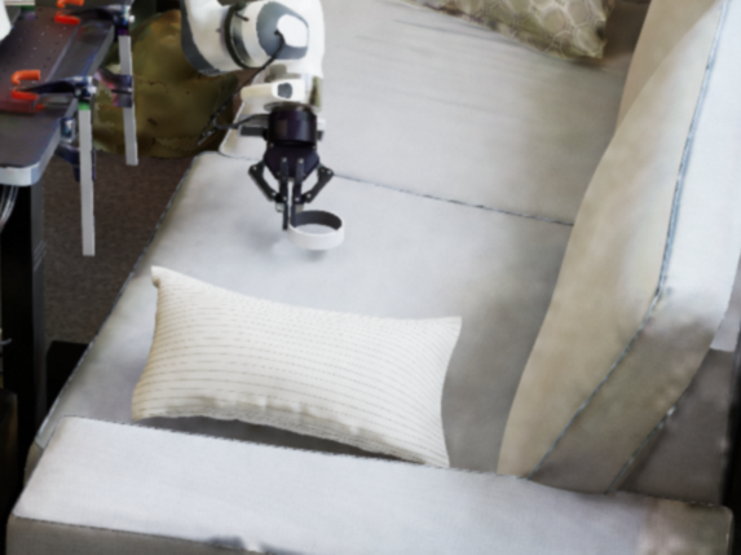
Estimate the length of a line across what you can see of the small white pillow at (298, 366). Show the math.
Actual size ≈ 39.4 cm
Opposite edges: (151, 344), (442, 388)
Size in pixels = √((442 − 151)² + (388 − 344)²) = 294 px
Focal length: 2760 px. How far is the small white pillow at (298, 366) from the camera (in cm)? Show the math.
Depth = focal length × actual size ÷ size in pixels = 2760 × 39.4 ÷ 294 = 369.9 cm
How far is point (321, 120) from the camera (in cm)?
420.3
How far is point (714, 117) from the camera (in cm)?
368.7
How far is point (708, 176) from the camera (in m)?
3.554
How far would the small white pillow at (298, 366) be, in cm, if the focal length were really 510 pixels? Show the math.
Depth = focal length × actual size ÷ size in pixels = 510 × 39.4 ÷ 294 = 68.3 cm
